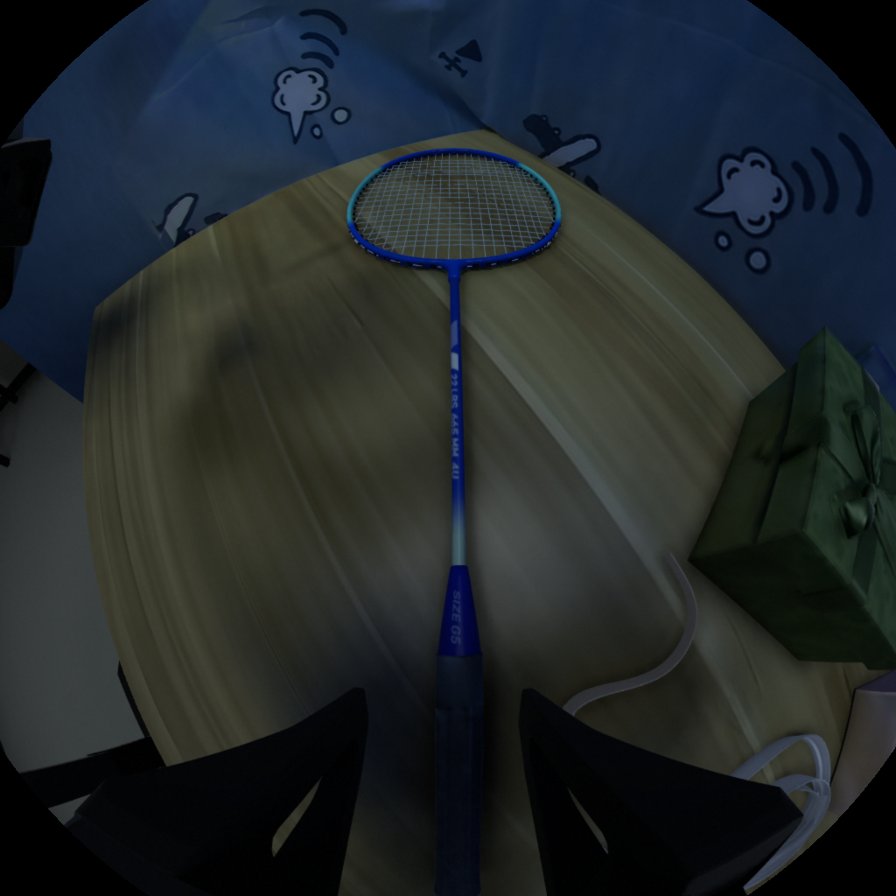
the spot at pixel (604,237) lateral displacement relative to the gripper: 15.0 cm to the right
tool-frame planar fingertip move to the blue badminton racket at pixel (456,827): 0.5 cm to the right, then 11.4 cm down
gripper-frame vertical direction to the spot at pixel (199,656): down
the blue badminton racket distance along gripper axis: 2.2 cm
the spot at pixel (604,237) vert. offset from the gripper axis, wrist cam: 26.3 cm up
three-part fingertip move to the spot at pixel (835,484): 17.5 cm to the right, then 5.5 cm up, then 1.8 cm forward
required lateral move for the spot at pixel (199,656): left
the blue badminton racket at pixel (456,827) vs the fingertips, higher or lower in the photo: lower
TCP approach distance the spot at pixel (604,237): 22.0 cm
